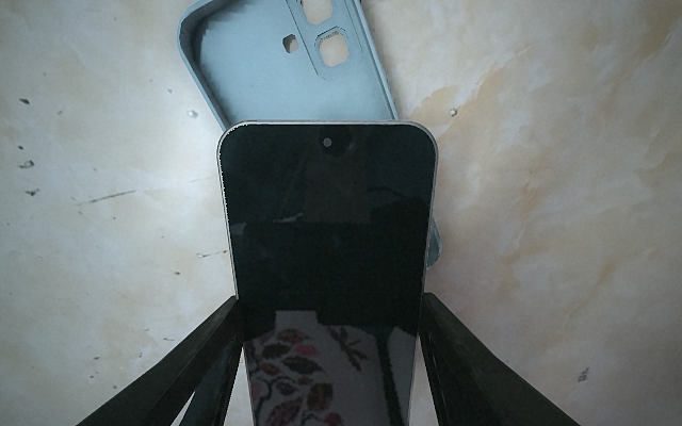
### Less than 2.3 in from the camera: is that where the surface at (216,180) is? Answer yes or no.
no

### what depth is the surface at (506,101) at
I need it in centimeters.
12.0 cm

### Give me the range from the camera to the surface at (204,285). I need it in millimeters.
149 mm

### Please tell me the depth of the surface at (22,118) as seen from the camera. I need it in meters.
0.120 m

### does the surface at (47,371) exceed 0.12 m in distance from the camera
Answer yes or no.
yes

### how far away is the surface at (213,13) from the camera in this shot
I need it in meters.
0.104 m

